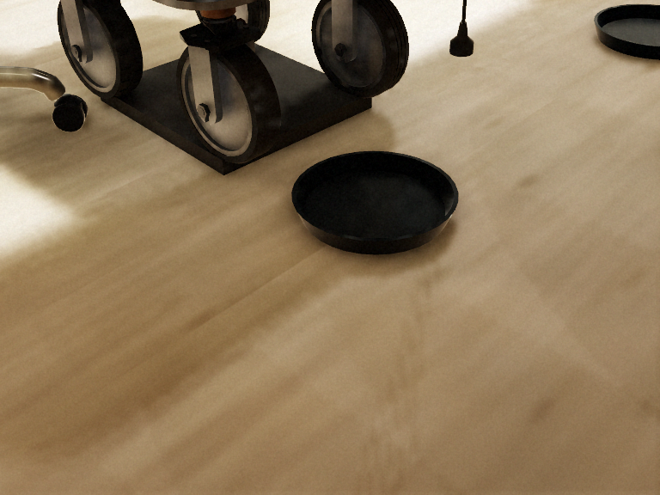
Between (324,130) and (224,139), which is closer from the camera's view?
(224,139)

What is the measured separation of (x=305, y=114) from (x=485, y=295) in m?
0.476

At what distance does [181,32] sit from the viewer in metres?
1.067

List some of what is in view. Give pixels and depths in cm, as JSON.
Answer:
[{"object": "power cable", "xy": [465, 42], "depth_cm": 112.0}, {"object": "dark round pan", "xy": [410, 211], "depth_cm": 107.8}]

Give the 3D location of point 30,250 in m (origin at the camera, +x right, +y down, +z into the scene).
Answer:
(-0.387, 0.004, 1.033)

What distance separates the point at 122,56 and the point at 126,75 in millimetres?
35

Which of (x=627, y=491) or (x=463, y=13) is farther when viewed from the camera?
(x=463, y=13)

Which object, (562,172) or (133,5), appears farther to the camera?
(133,5)

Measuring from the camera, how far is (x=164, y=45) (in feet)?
5.173

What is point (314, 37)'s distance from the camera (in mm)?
1324

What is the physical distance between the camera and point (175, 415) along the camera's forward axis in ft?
2.633

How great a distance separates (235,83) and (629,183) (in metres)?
0.572

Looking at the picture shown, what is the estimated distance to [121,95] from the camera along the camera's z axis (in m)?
1.337

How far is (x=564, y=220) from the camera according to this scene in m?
1.066

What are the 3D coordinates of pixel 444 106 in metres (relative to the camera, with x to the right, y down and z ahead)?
(0.192, -0.235, 1.340)

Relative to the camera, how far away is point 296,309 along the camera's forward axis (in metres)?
0.930

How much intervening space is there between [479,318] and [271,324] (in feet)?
0.778

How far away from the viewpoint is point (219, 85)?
1.077 meters
